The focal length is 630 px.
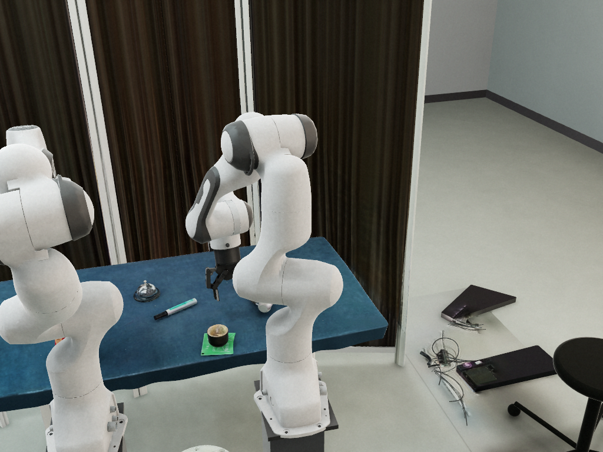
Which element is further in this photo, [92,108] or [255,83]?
[255,83]

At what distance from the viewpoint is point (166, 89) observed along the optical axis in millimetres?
2195

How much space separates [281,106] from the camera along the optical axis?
7.609 ft

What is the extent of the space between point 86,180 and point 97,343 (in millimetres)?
989

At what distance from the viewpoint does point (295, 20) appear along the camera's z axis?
2183mm

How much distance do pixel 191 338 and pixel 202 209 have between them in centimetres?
43.0

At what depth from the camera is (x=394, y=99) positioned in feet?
7.548

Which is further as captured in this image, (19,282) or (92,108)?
(92,108)

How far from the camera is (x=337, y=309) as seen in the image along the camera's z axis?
76.61 inches

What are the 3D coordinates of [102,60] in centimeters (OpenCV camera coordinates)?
(-65.6, -54.3, 207.5)

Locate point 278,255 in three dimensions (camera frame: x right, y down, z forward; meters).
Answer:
(-0.051, 0.065, 1.380)

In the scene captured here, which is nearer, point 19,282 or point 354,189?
point 19,282

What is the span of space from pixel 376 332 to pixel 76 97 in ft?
4.071

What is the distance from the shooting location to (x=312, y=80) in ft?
7.465

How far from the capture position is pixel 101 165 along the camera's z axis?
7.245 feet

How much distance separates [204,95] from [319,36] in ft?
1.497

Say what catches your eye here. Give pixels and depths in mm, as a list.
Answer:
- dark angular slab [464,308]: 3183 mm
- green packet [205,351]: 1762 mm
- dome shaped call bell [142,292]: 1996 mm
- small black cup [221,338]: 1755 mm
- stool [573,370]: 2098 mm
- black rectangular slab [516,363]: 2799 mm

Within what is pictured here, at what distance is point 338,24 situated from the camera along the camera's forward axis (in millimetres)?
2183
